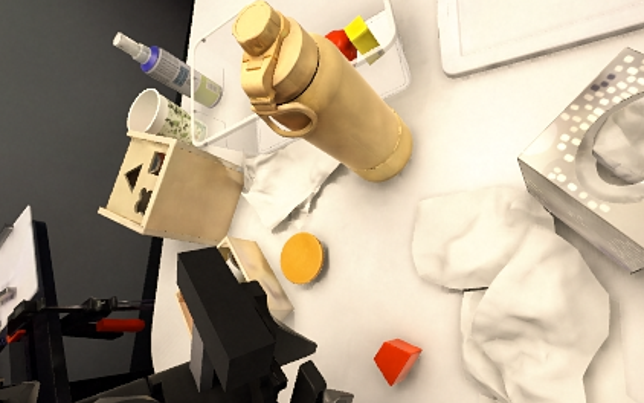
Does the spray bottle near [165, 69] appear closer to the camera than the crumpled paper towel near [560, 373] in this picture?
No.
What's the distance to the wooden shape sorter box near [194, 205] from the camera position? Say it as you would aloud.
Five hundred sixty-five millimetres.
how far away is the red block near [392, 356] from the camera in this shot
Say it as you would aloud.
Three hundred eighty millimetres.
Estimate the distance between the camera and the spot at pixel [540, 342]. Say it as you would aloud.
Three hundred twelve millimetres.
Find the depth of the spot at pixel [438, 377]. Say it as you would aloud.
Three hundred eighty-seven millimetres.
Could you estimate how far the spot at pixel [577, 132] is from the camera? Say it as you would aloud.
Two hundred fifty-three millimetres.
